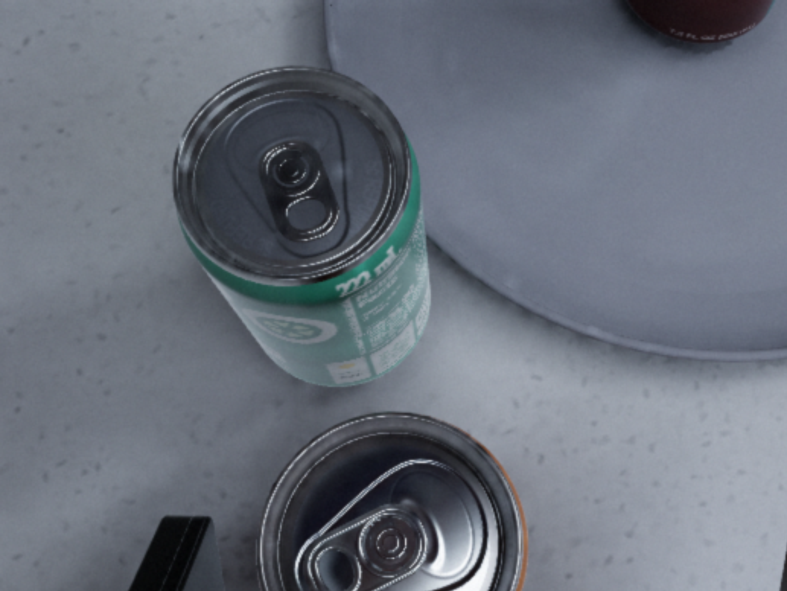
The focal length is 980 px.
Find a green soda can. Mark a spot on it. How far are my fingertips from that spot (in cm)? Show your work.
Where the fingertips would meet: pixel (501, 508), depth ≈ 16.0 cm
Green soda can: pixel (346, 227), depth ≈ 22.1 cm
Forward = object depth − fingertip depth = 22.1 − 16.0 = 6.1 cm
Right of the fingertips ≈ -3.4 cm
Down from the fingertips ≈ -5.1 cm
Total distance = √(forward² + right² + down²) = √(6.1² + (-3.4)² + (-5.1)²) = 8.6 cm
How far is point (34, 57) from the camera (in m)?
0.346
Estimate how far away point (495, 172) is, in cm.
33.5
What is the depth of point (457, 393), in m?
0.314
